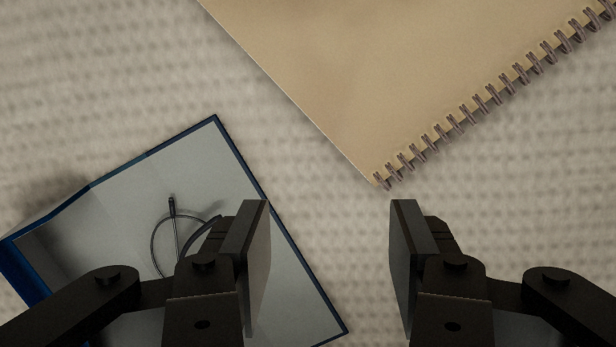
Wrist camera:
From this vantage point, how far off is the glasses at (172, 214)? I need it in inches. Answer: about 12.4 inches
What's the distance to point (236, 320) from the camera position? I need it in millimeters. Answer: about 86 millimeters
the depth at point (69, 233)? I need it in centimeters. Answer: about 32.7 centimeters
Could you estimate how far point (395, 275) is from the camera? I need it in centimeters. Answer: about 14.7 centimeters
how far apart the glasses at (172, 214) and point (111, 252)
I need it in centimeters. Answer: about 5.0 centimeters
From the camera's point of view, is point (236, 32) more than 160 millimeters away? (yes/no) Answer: yes
